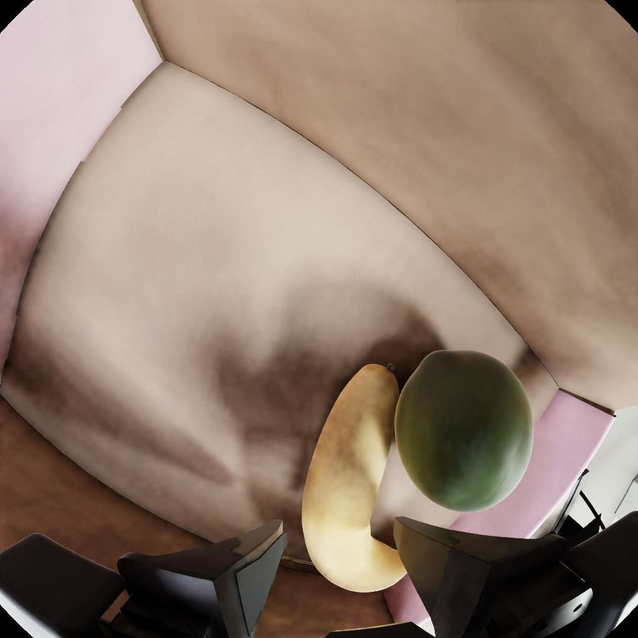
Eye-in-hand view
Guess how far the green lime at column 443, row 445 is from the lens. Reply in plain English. Maybe 82 millimetres.
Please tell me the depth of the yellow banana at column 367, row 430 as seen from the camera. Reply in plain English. Somewhere near 96 millimetres.
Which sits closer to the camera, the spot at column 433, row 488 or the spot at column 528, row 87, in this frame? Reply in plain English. That's the spot at column 528, row 87.
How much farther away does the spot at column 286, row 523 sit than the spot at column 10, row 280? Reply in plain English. Around 55 millimetres deeper.
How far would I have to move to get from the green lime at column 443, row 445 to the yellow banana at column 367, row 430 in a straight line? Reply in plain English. Best guess: 27 millimetres.
